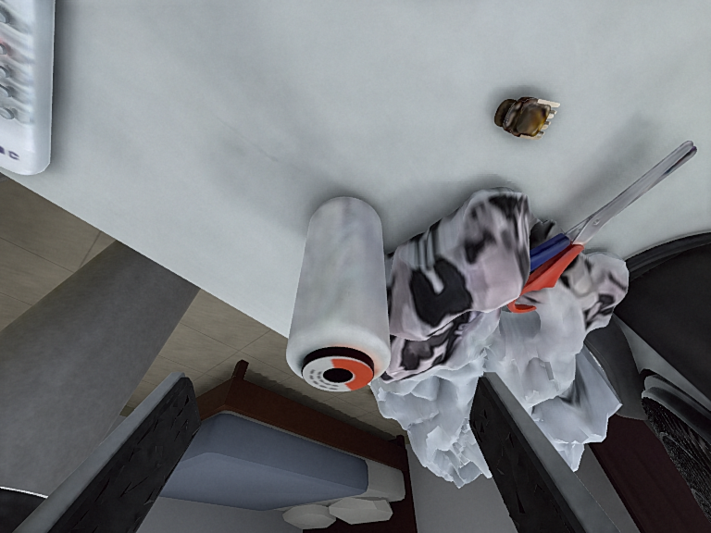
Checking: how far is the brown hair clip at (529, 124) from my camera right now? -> About 5.2 inches
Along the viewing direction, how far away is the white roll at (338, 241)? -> About 5.1 inches
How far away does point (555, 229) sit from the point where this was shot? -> About 7.1 inches
